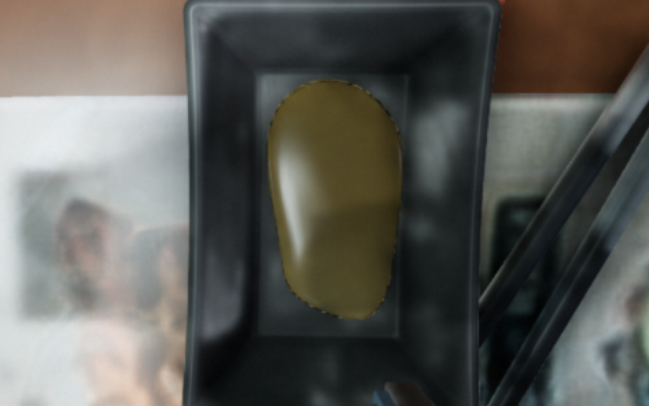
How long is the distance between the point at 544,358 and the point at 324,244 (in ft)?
0.204

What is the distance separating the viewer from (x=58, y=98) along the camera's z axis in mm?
255

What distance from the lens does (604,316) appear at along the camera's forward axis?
0.273m

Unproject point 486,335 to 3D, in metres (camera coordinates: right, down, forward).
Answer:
(0.039, 0.032, 0.265)

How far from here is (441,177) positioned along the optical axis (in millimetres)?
246

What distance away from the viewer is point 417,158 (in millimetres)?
251

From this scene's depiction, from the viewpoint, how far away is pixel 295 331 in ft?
0.841

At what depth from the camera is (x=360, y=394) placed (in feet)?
0.811

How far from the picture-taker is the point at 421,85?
0.815 feet

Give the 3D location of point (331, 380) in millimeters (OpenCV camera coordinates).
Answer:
(2, 42, 249)

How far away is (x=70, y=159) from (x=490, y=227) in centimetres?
10.5

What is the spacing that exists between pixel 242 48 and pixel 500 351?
0.100 metres

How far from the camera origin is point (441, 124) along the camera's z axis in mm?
245
